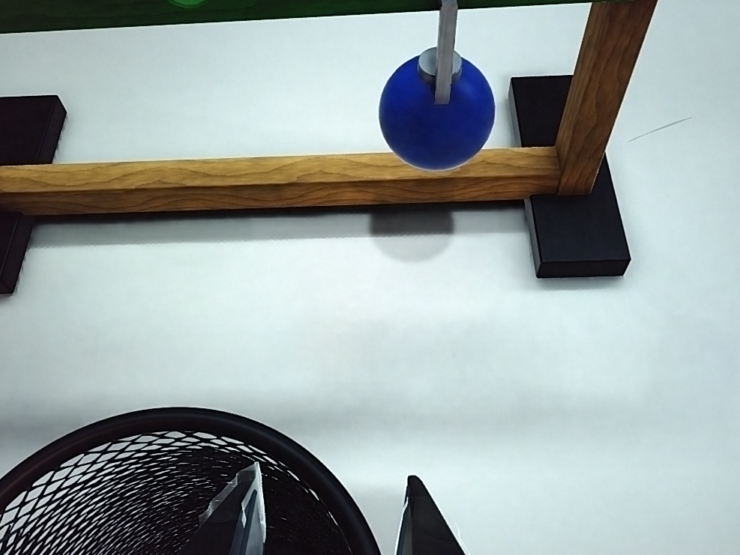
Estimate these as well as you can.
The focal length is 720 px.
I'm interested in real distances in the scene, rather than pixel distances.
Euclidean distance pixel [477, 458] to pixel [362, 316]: 2.7 inches
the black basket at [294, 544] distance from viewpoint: 9.0 inches
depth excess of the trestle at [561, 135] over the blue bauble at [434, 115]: 3.1 inches
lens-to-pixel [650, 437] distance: 9.6 inches
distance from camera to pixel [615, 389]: 10.0 inches
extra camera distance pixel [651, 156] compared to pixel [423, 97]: 4.6 inches
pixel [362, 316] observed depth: 10.8 inches
